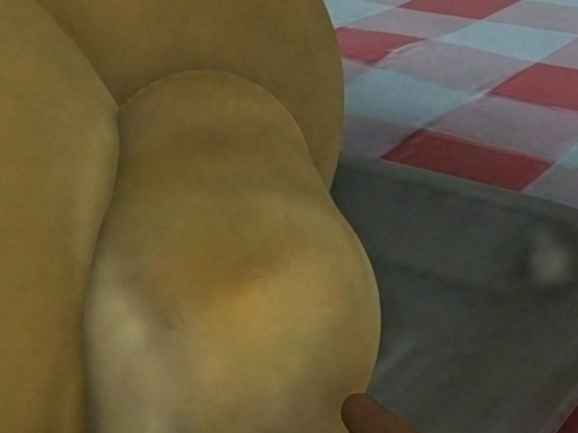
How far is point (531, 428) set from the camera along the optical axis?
0.486ft

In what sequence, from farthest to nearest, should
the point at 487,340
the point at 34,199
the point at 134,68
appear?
the point at 487,340 > the point at 134,68 > the point at 34,199

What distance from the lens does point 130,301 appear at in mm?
97

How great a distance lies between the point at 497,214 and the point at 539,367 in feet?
0.199

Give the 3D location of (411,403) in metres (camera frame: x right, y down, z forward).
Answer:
(0.020, 0.031, 0.176)

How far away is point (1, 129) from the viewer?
3.72 inches

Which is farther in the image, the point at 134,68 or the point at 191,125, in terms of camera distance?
the point at 134,68

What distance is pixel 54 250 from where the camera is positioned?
0.097 meters

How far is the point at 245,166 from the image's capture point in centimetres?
10.6

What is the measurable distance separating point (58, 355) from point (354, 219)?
0.140 metres

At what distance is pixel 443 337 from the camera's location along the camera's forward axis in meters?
0.196

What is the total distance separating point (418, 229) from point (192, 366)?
13.4 centimetres

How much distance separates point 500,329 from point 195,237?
10.8cm

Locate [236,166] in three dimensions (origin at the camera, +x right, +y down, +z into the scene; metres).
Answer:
(-0.005, -0.005, 0.106)

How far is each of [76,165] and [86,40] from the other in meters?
0.038

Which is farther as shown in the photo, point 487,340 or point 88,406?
point 487,340

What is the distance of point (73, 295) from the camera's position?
0.099 metres

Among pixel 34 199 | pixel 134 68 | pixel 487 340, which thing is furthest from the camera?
pixel 487 340

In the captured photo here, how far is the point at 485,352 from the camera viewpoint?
0.184 metres

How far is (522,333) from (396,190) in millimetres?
56

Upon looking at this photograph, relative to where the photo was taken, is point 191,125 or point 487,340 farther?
point 487,340

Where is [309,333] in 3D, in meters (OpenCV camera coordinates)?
(0.002, 0.011, 0.098)

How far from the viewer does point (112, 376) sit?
9.8 cm
